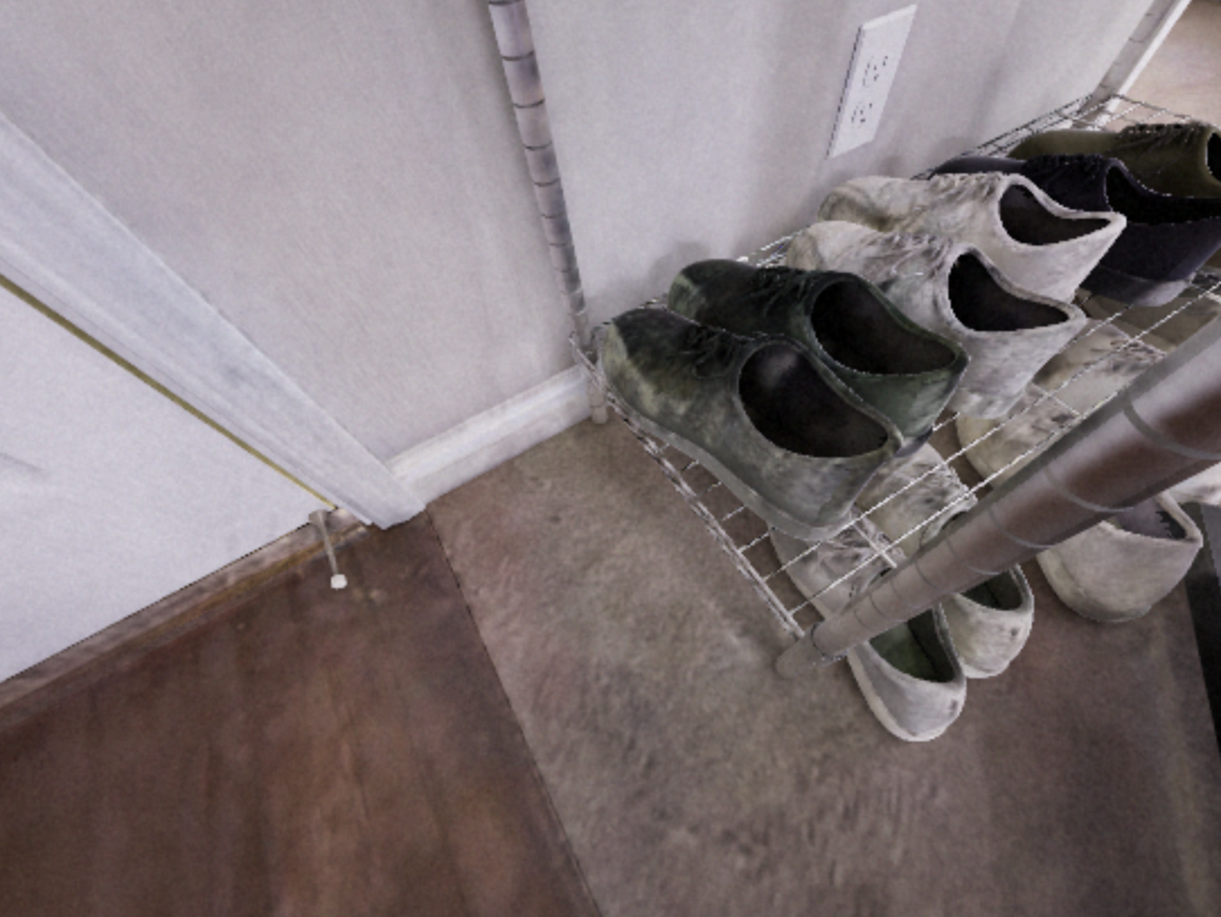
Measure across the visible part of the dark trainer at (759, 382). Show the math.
Physical size ≈ 12.3 cm
Opposite edges: (699, 461), (792, 339)
Size in the image = √((792 - 699)² + (461 - 339)²) = 153 px
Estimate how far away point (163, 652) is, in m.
0.516
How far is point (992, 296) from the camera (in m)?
0.399
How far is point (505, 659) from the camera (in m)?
0.475
